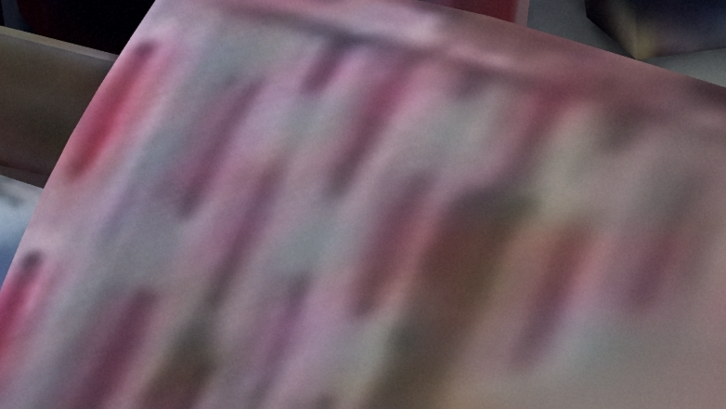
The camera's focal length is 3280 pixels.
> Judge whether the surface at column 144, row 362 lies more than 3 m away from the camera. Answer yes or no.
No
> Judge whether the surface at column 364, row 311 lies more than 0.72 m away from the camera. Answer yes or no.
Yes
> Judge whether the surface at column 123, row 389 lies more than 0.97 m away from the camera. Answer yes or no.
Yes
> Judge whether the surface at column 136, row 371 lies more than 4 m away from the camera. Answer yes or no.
No
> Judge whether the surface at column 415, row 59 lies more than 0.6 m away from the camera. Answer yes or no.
Yes
